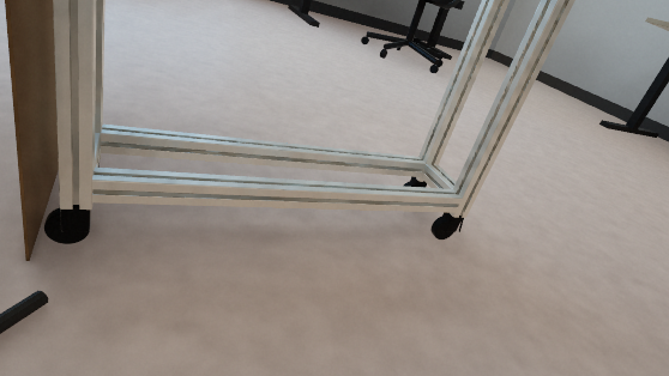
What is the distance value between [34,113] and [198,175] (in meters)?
0.223

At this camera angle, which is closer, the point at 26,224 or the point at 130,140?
the point at 26,224

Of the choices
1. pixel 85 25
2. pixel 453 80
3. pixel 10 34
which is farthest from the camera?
pixel 453 80

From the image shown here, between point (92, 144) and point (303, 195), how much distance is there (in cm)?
31.9

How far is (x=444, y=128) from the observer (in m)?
0.951

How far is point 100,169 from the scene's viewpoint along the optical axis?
2.010ft

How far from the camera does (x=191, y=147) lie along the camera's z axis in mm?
768

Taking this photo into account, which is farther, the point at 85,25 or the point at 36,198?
the point at 36,198

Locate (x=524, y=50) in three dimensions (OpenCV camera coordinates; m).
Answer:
(0.348, -0.251, 0.757)

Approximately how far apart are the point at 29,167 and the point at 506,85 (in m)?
0.773

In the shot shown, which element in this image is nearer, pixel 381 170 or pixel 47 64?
pixel 47 64

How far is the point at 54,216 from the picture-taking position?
605 millimetres

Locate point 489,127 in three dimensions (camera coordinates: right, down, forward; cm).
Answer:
(31.0, -12.1, 82.7)

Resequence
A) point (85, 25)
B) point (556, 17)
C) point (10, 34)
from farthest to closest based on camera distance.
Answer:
point (556, 17)
point (85, 25)
point (10, 34)

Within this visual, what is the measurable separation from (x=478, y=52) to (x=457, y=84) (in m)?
0.079

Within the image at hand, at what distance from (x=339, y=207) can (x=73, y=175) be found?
41.2 centimetres

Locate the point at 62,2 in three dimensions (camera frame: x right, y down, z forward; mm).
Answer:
(-297, -203, 470)

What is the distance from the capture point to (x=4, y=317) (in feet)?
1.595

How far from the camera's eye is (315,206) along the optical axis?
0.747 metres

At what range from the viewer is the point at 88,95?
52.7cm

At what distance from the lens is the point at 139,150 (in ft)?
2.424

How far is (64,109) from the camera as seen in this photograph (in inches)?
20.73

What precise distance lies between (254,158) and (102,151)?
25.7 centimetres
